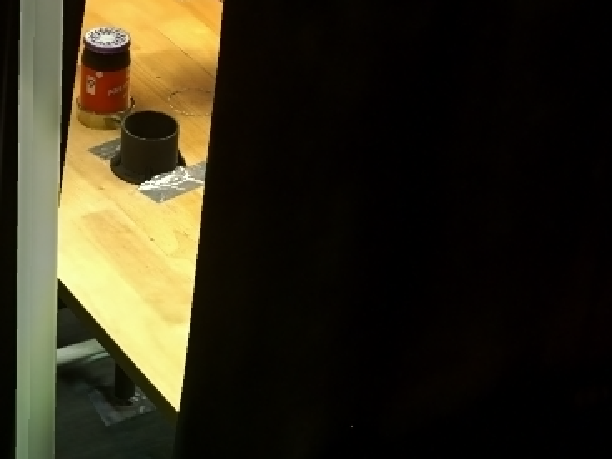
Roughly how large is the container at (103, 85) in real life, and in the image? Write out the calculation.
Actual span ≈ 7.3 cm
Edge pixels: (79, 79), (131, 79)
Apparent span = 131 - 79 = 52 px
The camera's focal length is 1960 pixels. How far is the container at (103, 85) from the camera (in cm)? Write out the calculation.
Depth = focal length · actual span / apparent span = 1960 · 7.3 / 52 = 275.2 cm
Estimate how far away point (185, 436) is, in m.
1.92
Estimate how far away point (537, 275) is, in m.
2.24
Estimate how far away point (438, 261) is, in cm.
210.6
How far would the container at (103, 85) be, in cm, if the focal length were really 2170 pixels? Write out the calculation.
Depth = focal length · actual span / apparent span = 2170 · 7.3 / 52 = 304.6 cm
